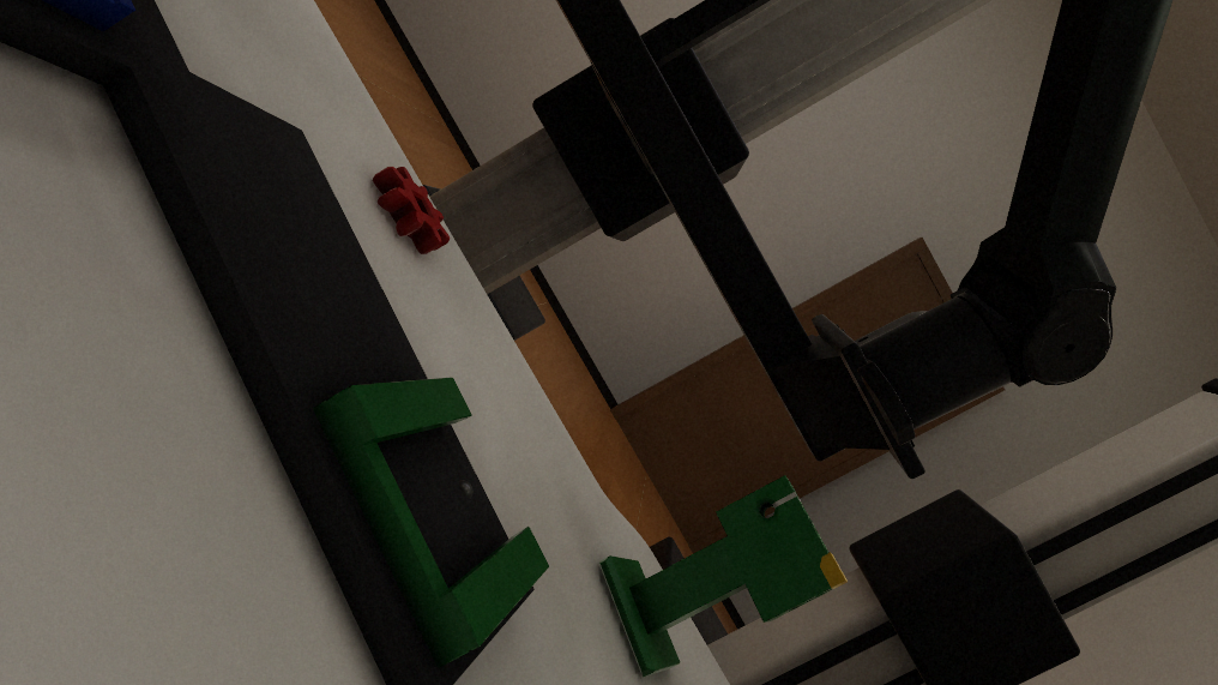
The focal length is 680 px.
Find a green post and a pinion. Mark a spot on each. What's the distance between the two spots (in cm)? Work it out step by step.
Green post: at (791, 551), depth ≈ 27.8 cm
Pinion: at (421, 218), depth ≈ 27.8 cm
Gap in the image plane ≈ 20.3 cm
Depth gap = 27.8 − 27.8 = 0.0 cm
Distance = √(gap in the image plane² + depth gap²) = √(20.3² + 0.0²) = 20.3 cm
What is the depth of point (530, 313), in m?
1.146
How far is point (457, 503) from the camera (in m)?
0.187
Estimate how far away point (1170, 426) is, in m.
0.876
